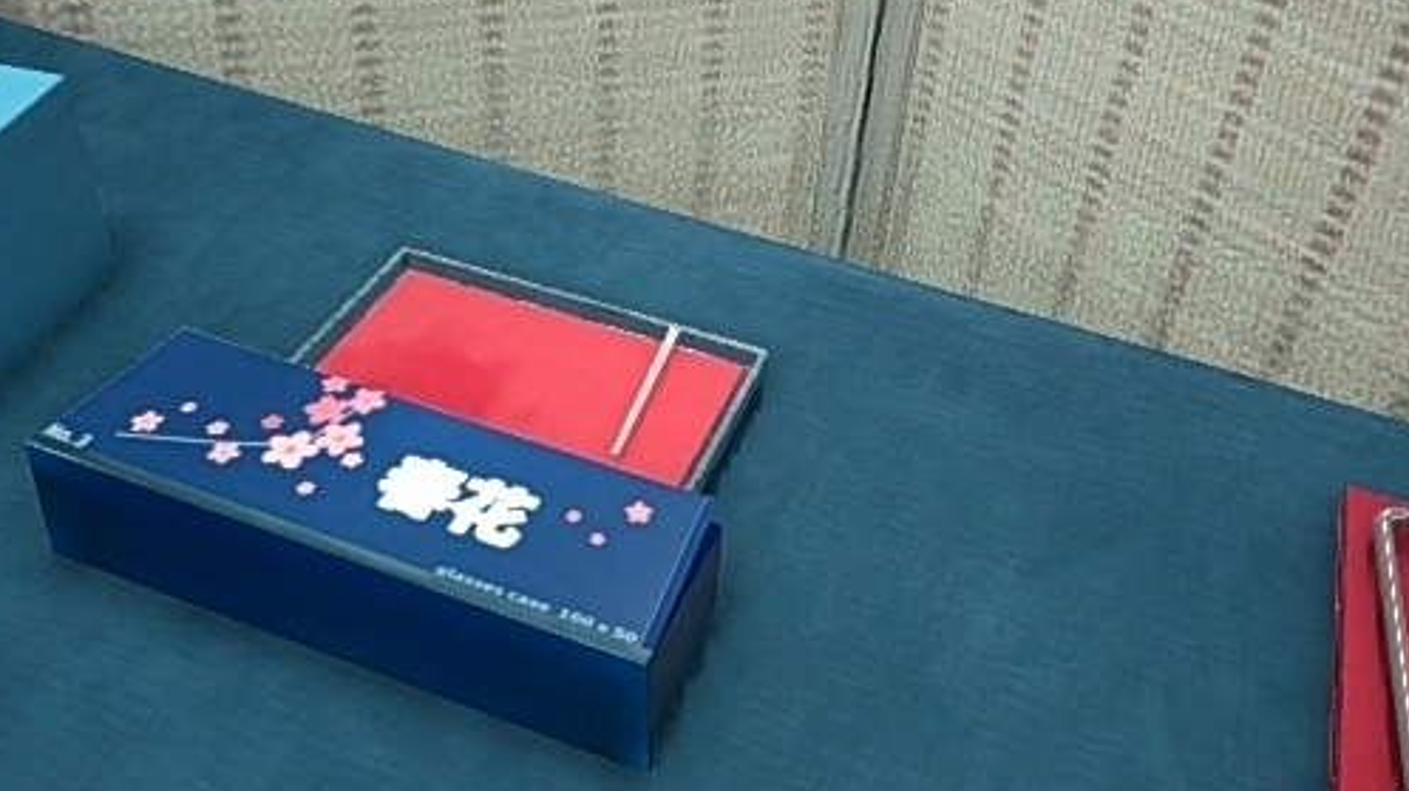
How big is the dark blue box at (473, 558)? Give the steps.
Real size ~ 16.6 cm
Edge pixels: (71, 409), (697, 642)
Size in pixels = sqrt((697 - 71)**2 + (642 - 409)**2) = 668 px
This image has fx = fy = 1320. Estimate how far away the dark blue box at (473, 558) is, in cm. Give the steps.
Distance from the camera = focal length * real size / size in pixels = 1320 * 16.6 / 668 = 32.8 cm
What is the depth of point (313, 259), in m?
0.44
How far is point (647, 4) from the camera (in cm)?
75.0
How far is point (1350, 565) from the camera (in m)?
0.36
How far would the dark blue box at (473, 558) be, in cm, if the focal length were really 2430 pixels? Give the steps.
Distance from the camera = focal length * real size / size in pixels = 2430 * 16.6 / 668 = 60.4 cm
